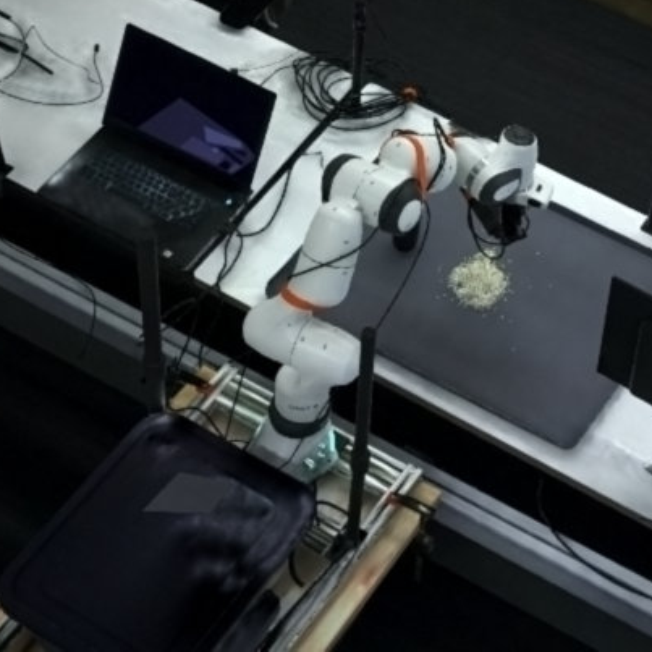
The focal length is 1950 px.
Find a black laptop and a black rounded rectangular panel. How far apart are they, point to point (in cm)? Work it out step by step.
Black laptop: pixel (182, 144), depth ≈ 458.0 cm
Black rounded rectangular panel: pixel (59, 583), depth ≈ 364.4 cm
Difference in the image plane ≈ 88.3 cm
Depth difference = 458.0 - 364.4 = 93.6 cm
Total distance = √(difference in the image plane² + depth difference²) = √(88.3² + 93.6²) = 128.7 cm
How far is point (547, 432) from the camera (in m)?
4.23
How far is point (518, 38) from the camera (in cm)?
611.2
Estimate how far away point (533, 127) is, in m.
5.87
